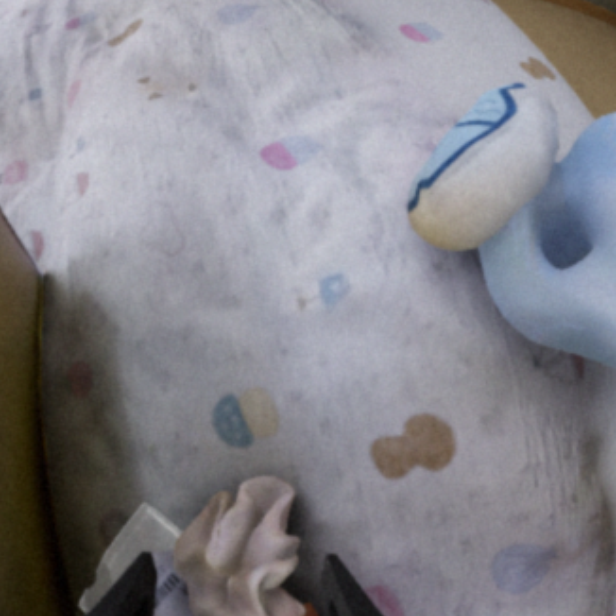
[request] In this photo, does the spot at column 335, row 562 lie less than 5 cm from the point the shot was taken from?
[a] Yes [b] No
[reply] b
[request] Please compare the spot at column 25, row 282 and the spot at column 248, row 526 and say which is nearer to the camera.
[a] the spot at column 248, row 526 [b] the spot at column 25, row 282
[reply] a
[request] Which is further off, the spot at column 129, row 61 or the spot at column 206, row 399?
[a] the spot at column 206, row 399 [b] the spot at column 129, row 61
[reply] b
[request] What's the depth of the spot at column 380, row 526 in this frame?
[a] 20.0 cm [b] 11.5 cm
[reply] b
